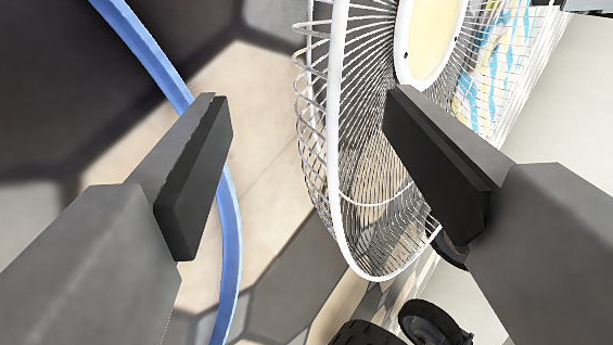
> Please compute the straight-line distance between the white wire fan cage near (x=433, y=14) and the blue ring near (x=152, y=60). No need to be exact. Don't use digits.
Twenty-five centimetres.
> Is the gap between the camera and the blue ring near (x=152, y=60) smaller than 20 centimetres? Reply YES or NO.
YES.
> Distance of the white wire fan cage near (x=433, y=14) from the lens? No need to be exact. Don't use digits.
Twenty-five centimetres.
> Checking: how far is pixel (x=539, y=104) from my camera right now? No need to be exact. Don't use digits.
One hundred forty-eight centimetres.
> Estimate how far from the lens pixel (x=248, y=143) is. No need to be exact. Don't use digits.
Fifteen centimetres.
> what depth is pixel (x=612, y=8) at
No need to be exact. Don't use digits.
Thirty-four centimetres.
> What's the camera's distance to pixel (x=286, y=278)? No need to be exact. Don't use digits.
Twenty-four centimetres.
